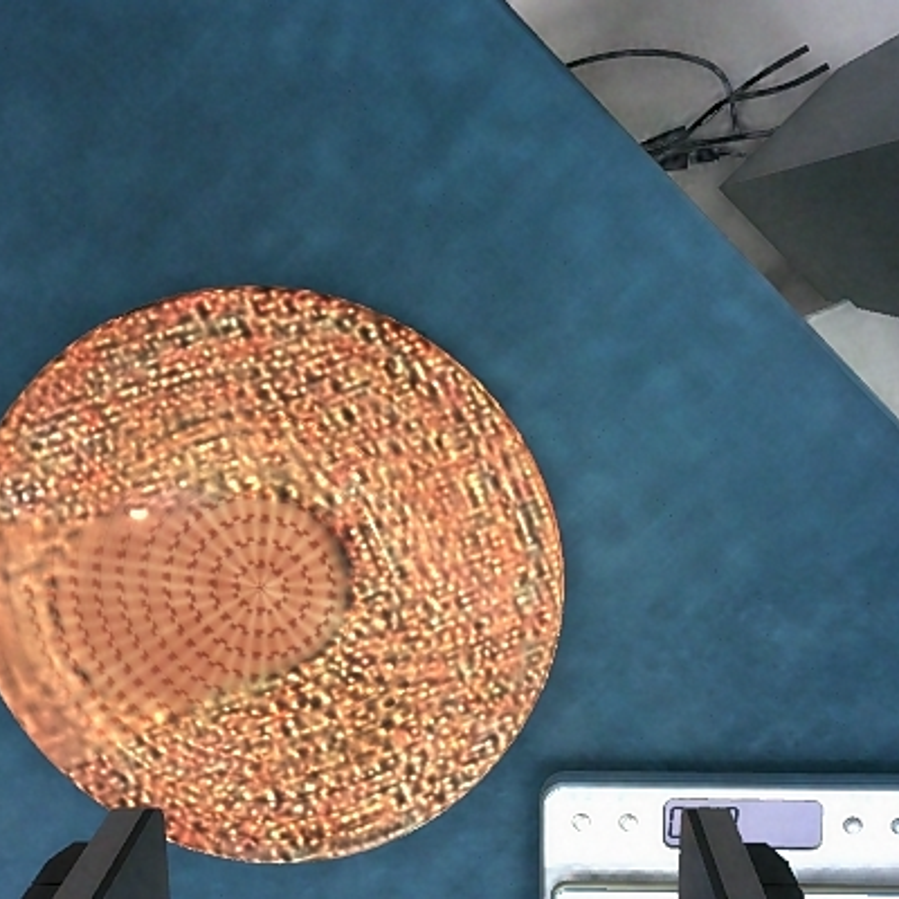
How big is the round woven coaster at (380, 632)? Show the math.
True span ≈ 15.5 cm
Edge pixels: (51, 359), (476, 784)
Apparent span = √((476 - 51)² + (784 - 359)²) = 601 px
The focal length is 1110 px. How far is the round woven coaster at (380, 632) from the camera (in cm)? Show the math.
Distance = focal length × true span / apparent span = 1110 × 15.5 / 601 = 28.6 cm
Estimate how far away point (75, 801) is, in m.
0.305
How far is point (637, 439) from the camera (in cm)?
27.9
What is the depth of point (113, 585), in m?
0.287
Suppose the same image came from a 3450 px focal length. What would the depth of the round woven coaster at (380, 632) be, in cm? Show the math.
Distance = focal length × true span / apparent span = 3450 × 15.5 / 601 = 89.0 cm
